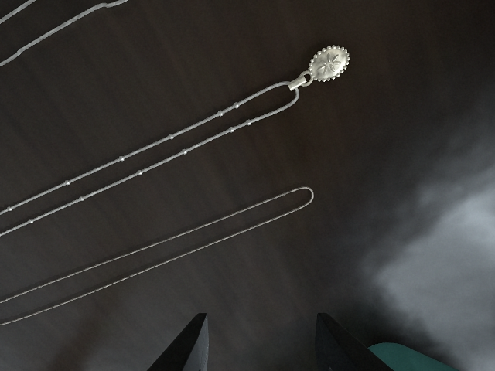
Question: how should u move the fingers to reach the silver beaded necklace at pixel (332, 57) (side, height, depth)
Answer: 1 in right; 3 in up; 2 in forward

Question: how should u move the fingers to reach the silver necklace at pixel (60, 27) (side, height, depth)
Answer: 3 in left; 4 in up; 2 in forward

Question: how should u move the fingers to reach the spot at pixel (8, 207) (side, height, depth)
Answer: 5 in left; 1 in up; 3 in forward

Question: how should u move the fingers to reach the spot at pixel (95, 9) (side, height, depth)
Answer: 2 in left; 4 in up; 2 in forward

